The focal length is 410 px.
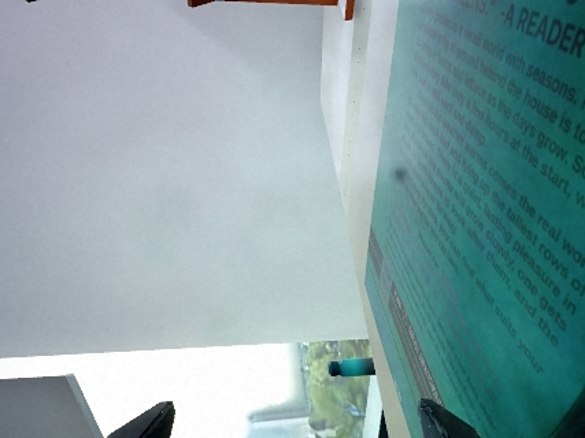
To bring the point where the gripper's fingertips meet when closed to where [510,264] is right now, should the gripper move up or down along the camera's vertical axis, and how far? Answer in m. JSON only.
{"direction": "up", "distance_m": 0.032}

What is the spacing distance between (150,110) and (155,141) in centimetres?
10.1

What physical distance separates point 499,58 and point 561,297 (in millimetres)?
70

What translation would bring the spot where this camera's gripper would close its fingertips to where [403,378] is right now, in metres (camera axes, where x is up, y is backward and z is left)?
(-0.045, -0.124, -0.061)

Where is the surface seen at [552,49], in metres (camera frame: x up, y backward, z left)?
(0.041, -0.096, -0.062)

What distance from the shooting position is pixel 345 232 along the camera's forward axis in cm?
150.3

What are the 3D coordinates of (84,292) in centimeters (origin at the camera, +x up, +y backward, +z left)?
(-28.9, -163.8, 81.9)

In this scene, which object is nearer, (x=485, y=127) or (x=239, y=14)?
(x=485, y=127)

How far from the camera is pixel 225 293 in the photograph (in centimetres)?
167.6

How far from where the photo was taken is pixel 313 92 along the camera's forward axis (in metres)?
1.140

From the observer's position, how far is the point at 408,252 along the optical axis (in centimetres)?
20.8

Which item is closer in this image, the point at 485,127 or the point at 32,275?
the point at 485,127

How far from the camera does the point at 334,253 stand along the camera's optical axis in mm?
1572

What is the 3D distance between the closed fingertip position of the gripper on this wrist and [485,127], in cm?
9.8

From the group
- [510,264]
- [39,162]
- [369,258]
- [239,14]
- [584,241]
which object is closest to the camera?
[584,241]

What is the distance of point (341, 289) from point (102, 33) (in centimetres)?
121.1

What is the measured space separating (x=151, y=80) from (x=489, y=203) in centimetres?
112.5

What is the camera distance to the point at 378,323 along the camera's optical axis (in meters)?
0.278

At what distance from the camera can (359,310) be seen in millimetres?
1765

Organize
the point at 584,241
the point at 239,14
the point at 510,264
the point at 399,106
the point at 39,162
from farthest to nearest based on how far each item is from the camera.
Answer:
the point at 39,162
the point at 239,14
the point at 399,106
the point at 510,264
the point at 584,241

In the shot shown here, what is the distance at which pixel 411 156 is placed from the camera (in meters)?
0.194

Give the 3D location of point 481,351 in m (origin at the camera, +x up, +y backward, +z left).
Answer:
(-0.048, -0.146, -0.069)

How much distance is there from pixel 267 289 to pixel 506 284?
1.578 meters

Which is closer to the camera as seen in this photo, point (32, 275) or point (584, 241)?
point (584, 241)

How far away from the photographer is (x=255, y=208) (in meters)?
1.412

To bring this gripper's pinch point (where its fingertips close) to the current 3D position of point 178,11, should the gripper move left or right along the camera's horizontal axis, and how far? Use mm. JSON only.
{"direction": "left", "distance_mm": 275}

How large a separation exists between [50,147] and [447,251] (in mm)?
1330
